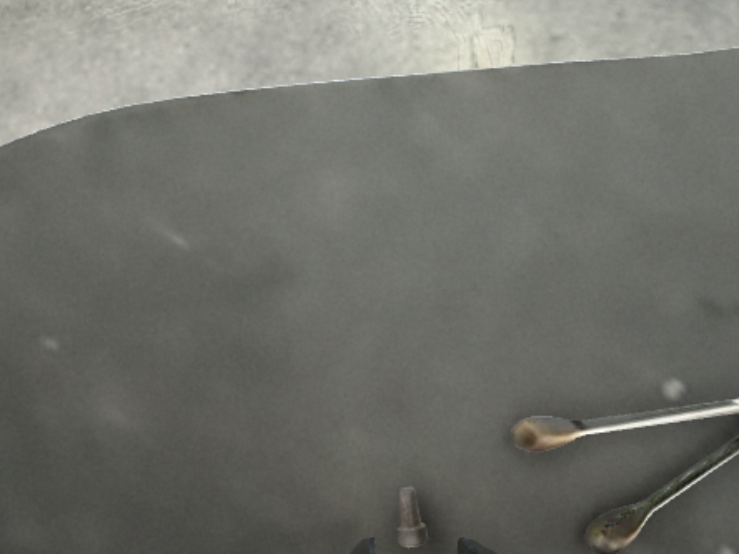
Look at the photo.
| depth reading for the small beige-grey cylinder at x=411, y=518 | 9 cm. |
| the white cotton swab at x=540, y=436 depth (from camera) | 9 cm. |
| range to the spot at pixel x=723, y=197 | 11 cm. |
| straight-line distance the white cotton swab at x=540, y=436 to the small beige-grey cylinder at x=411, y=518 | 3 cm. |
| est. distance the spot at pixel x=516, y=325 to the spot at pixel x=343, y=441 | 5 cm. |
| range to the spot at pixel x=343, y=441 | 10 cm. |
